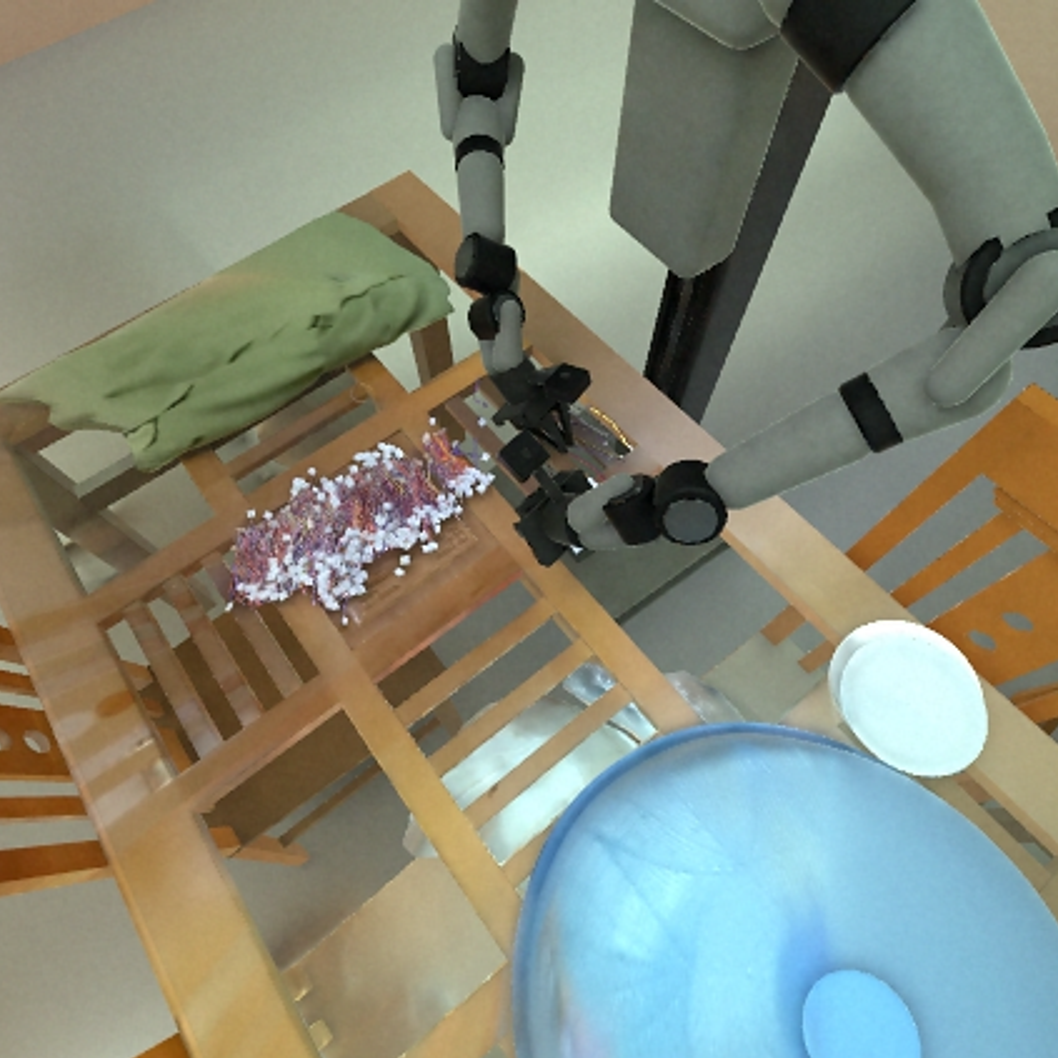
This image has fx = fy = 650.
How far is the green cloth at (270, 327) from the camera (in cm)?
98.5
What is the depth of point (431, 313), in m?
1.007
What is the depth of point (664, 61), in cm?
66.9
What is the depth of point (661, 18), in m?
0.644
